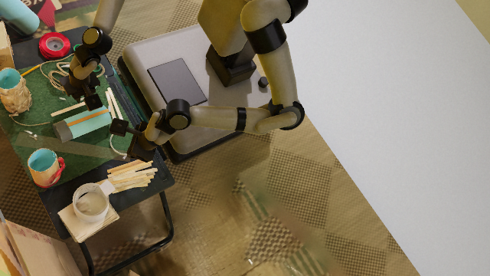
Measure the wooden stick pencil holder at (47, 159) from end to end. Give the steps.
Real span: about 9.9 cm
Edge pixels: (32, 179), (56, 155)
Span in the image = sqrt((56 - 32)^2 + (179 - 155)^2) = 34 px
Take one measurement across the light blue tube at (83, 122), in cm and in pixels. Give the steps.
Real span: about 17.4 cm
Edge pixels: (55, 134), (109, 112)
Span in the image = sqrt((109 - 55)^2 + (134 - 112)^2) = 58 px
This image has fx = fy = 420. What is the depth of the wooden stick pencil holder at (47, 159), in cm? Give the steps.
Distance from the camera = focal length * real span / span in the image = 420 * 9.9 / 34 = 122.3 cm
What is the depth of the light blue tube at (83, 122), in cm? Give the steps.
Distance from the camera = focal length * real span / span in the image = 420 * 17.4 / 58 = 126.0 cm
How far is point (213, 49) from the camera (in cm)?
156.2
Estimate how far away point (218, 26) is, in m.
1.249
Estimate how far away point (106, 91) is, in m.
1.403
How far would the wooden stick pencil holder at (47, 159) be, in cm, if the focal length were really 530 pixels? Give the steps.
Distance from the camera = focal length * real span / span in the image = 530 * 9.9 / 34 = 154.3 cm
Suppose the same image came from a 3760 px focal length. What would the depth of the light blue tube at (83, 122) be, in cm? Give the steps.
Distance from the camera = focal length * real span / span in the image = 3760 * 17.4 / 58 = 1128.0 cm
